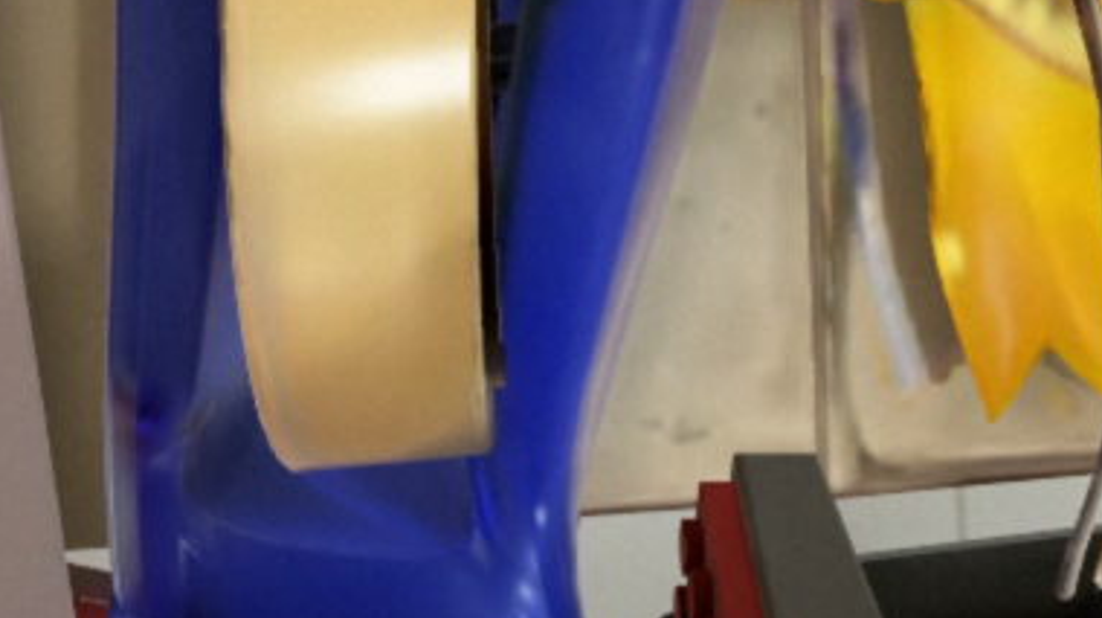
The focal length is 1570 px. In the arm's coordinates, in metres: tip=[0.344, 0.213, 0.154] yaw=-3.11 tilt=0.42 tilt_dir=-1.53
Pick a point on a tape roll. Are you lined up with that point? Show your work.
Tape roll: at (326, 134)
Spot straight below the gripper: (353, 381)
Error right in the picture: about -0.001 m
Error up in the picture: about 0.025 m
Picture right, in the arm's axes = (cos(yaw), sin(yaw)) = (cos(-3.11), sin(-3.11)) = (-1.000, -0.032)
Picture up, in the arm's axes = (-sin(yaw), cos(yaw)) = (0.032, -1.000)
Move = error right * picture right + error up * picture up = -0.001 * (-1.000, -0.032) + 0.025 * (0.032, -1.000) = (0.002, -0.025) m
Target = tip + move = (0.344, 0.213) + (0.002, -0.025) = (0.346, 0.188) m
Distance to move = sqrt(0.002^2 + (-0.025)^2) = 0.025 m
Lined up (within 0.02 m)? 0.025 >= 0.02, so no
